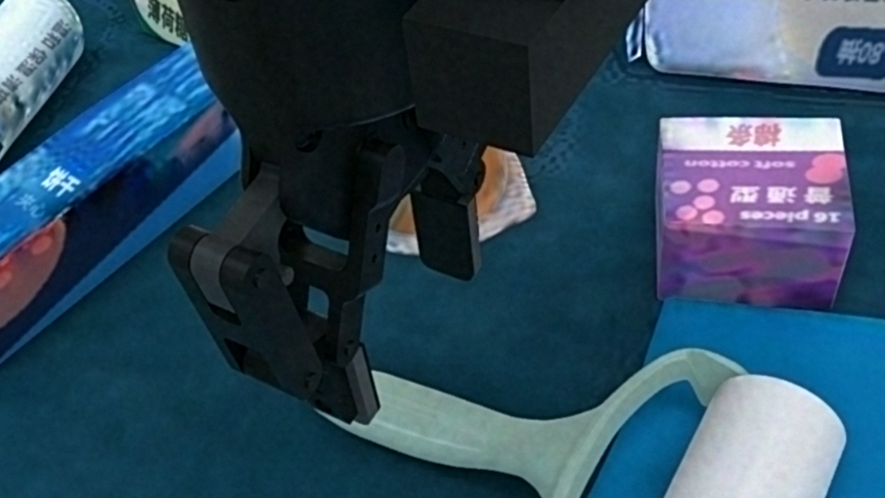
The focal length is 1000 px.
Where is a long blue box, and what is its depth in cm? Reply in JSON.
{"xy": [91, 186], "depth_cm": 44.8}
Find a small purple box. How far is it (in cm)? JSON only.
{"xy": [723, 239], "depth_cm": 38.1}
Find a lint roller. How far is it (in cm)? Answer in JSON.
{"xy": [773, 485], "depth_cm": 30.1}
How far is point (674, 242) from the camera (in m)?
0.388
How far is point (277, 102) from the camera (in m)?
0.231
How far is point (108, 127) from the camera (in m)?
0.477
